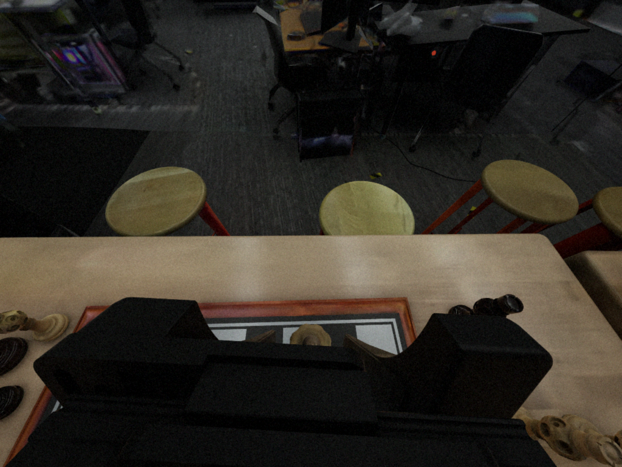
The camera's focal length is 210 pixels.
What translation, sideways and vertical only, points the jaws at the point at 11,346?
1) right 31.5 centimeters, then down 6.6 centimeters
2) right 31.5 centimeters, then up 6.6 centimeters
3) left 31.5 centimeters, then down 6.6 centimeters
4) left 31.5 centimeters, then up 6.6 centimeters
3
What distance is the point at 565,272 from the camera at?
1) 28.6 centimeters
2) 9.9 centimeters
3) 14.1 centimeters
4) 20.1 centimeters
1
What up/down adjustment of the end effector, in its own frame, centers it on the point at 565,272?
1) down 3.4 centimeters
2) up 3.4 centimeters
1
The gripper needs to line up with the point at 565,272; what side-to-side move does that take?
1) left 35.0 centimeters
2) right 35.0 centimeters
2
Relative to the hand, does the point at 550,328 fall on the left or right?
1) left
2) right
2
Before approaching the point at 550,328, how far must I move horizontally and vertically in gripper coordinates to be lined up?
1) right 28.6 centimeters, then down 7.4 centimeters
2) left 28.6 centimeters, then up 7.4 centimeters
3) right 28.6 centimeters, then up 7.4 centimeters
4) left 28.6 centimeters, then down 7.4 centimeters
1
